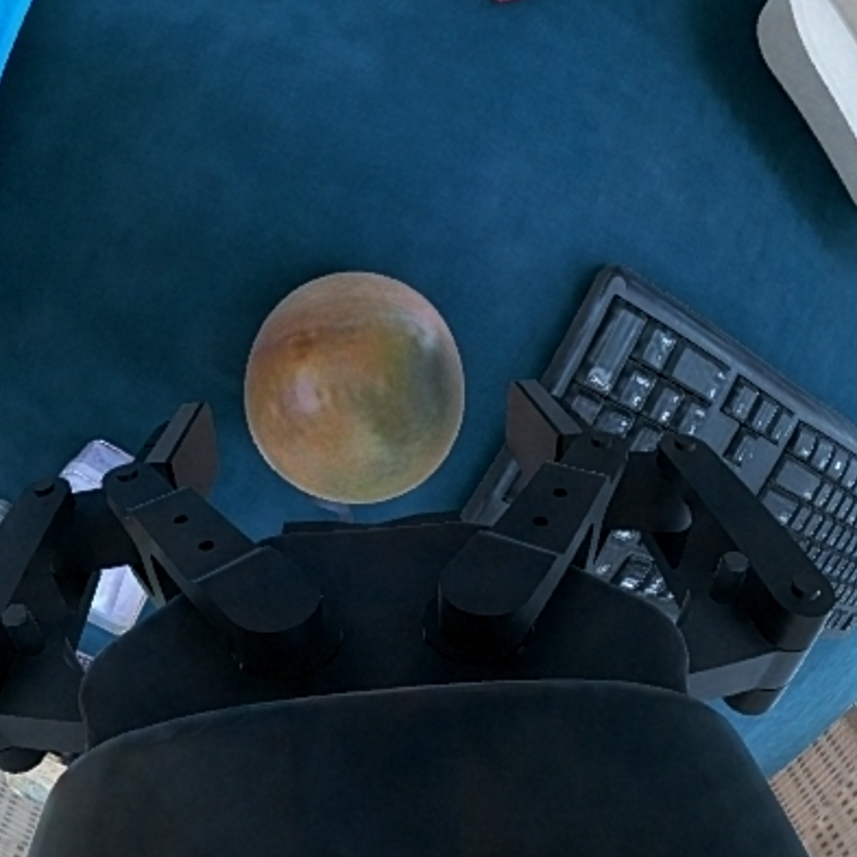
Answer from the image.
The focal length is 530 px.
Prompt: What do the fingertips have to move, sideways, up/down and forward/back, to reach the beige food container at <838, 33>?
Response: right 259 mm, up 177 mm, forward 58 mm

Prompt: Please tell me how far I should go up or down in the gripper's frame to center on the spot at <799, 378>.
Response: down 18 mm

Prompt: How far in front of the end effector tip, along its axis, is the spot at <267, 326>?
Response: 18 mm

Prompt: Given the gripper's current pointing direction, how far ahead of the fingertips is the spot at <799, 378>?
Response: 58 mm

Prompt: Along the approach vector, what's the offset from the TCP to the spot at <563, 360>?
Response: 43 mm

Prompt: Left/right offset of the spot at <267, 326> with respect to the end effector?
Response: left 29 mm

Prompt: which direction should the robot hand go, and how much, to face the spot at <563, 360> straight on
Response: right 82 mm, up 1 mm

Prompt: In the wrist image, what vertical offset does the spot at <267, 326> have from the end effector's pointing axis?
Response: up 23 mm

